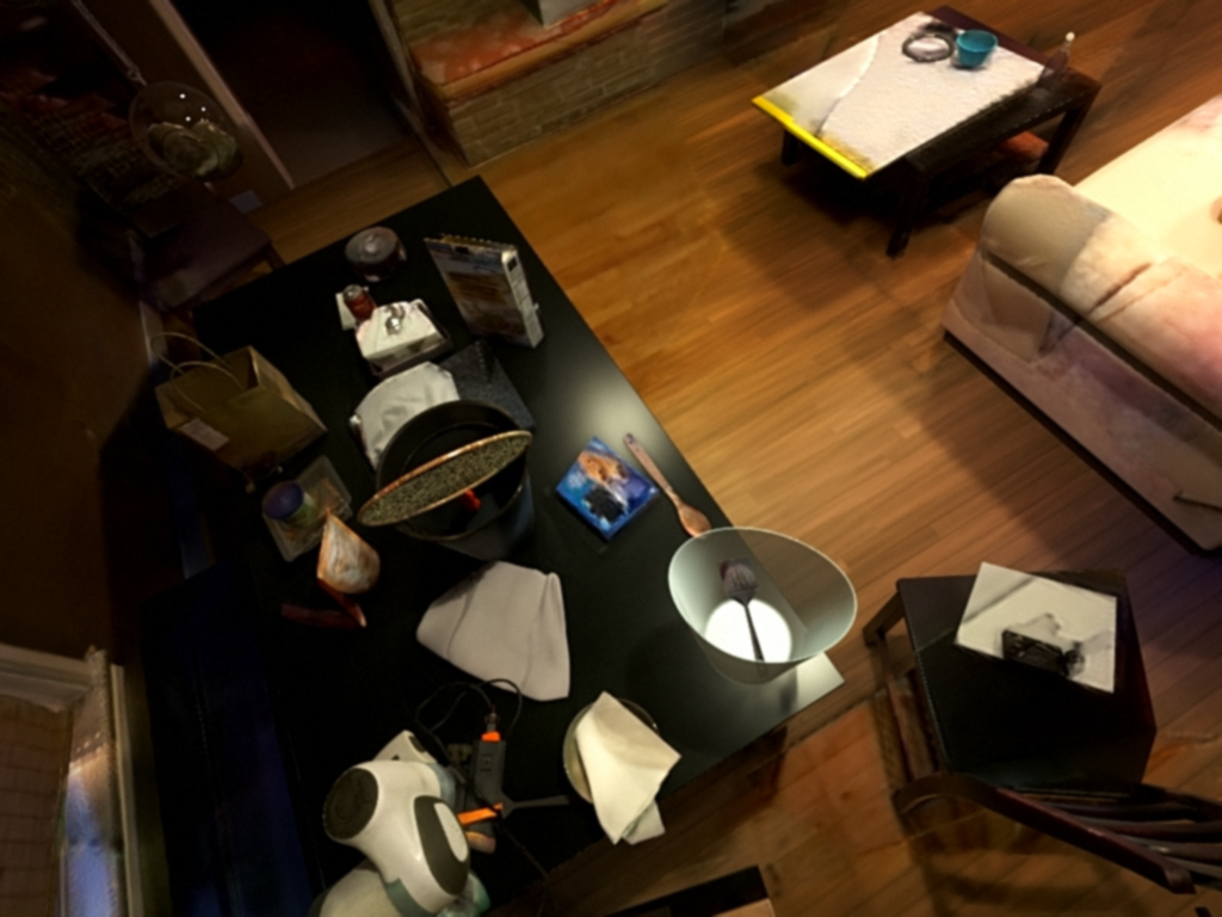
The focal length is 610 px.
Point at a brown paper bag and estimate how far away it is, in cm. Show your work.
Location: (240, 416)
Endpoints: (185, 439), (265, 359)
Size in the image = √((265 − 185)² + (439 − 359)²) = 113 px
Physical size ≈ 22.8 cm
Depth = focal length × physical size ÷ size in the image = 610 × 22.8 ÷ 113 = 123.1 cm
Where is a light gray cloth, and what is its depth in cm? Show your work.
Location: (528, 604)
Endpoints: (439, 597), (567, 645)
Size in the image = √((567 − 439)² + (645 − 597)²) = 137 px
Physical size ≈ 28.5 cm
Depth = focal length × physical size ÷ size in the image = 610 × 28.5 ÷ 137 = 126.9 cm
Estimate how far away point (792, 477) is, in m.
2.102
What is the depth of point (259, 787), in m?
1.431
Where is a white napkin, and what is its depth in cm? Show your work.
Location: (609, 745)
Endpoints: (587, 776), (677, 752)
Size in the image = √((677 − 587)² + (776 − 752)²) = 93 px
Physical size ≈ 15.5 cm
Depth = focal length × physical size ÷ size in the image = 610 × 15.5 ÷ 93 = 101.7 cm
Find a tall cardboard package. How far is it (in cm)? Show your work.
Location: (480, 295)
Endpoints: (468, 238), (523, 346)
Size in the image = √((523 − 468)² + (346 − 238)²) = 121 px
Physical size ≈ 29.7 cm
Depth = focal length × physical size ÷ size in the image = 610 × 29.7 ÷ 121 = 149.7 cm
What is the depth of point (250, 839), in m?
1.379
